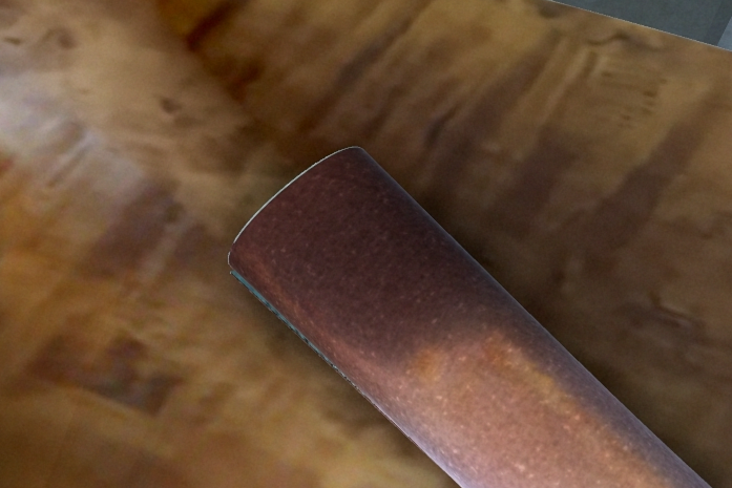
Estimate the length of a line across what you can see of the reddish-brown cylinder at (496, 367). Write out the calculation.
Real span ≈ 3.2 cm
Opposite edges: (419, 448), (539, 323)
Span in pixels = √((539 − 419)² + (448 − 323)²) = 173 px
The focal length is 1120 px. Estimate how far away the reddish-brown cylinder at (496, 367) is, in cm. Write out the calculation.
Depth = focal length × real span ÷ span in pixels = 1120 × 3.2 ÷ 173 = 20.7 cm
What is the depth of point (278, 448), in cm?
22.1
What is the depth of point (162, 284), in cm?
23.5
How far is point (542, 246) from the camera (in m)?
0.235
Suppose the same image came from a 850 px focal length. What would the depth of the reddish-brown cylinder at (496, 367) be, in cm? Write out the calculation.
Depth = focal length × real span ÷ span in pixels = 850 × 3.2 ÷ 173 = 15.7 cm
